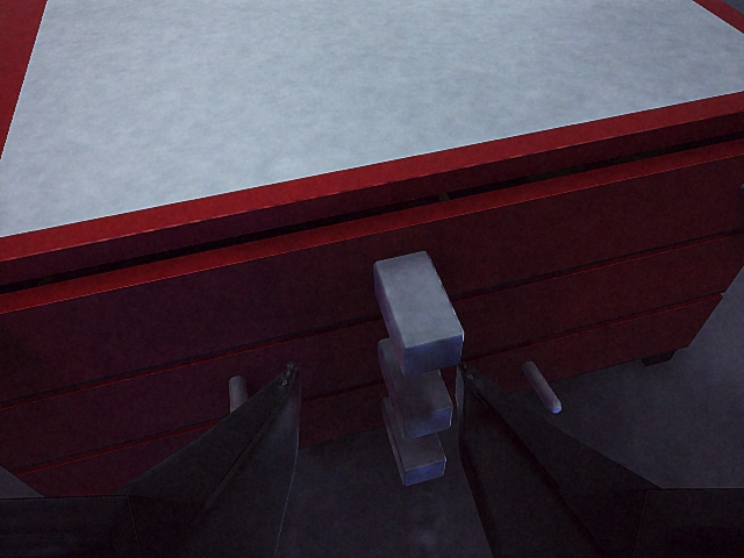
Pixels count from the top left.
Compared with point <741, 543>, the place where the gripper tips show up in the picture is higher.
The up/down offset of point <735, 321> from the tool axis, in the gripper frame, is 3.7 centimetres down.
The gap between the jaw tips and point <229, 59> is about 10.6 centimetres.
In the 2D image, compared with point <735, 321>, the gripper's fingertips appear lower.
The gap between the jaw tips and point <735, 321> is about 20.5 centimetres.
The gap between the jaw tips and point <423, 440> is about 4.9 centimetres.
